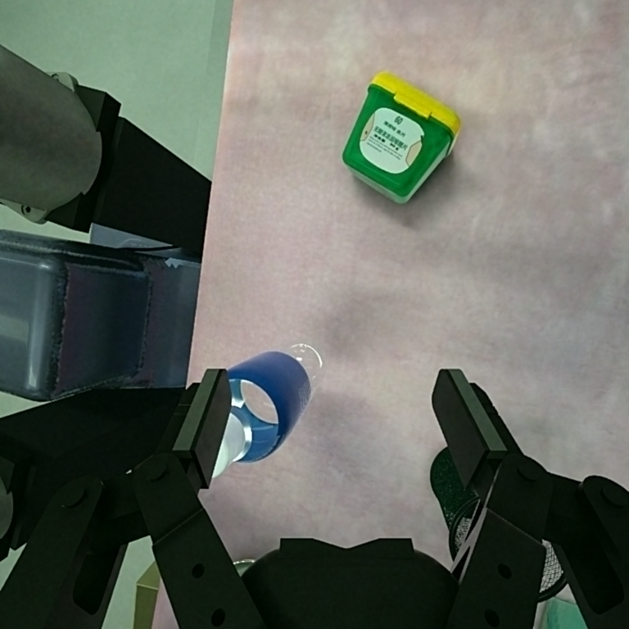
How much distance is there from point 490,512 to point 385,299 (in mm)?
278

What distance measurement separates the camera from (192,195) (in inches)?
22.22

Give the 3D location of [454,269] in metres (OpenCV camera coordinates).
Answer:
(0.148, -0.048, 0.325)

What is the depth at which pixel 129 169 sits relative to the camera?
1.390 feet

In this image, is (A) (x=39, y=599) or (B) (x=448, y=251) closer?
(A) (x=39, y=599)

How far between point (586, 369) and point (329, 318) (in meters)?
0.262

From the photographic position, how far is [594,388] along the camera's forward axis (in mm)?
306

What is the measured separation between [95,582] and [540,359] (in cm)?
37.1

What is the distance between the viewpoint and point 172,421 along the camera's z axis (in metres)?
0.104

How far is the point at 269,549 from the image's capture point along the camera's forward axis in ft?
1.245

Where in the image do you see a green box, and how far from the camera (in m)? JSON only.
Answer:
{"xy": [386, 140], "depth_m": 0.272}

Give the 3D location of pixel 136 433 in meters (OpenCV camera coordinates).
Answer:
(-0.376, 0.252, 0.651)

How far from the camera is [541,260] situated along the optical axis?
30.9 centimetres

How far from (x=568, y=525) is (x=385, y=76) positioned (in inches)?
12.36

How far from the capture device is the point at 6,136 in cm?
30.1

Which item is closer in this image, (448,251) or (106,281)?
(448,251)

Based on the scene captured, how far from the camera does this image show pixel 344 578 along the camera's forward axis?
0.066m
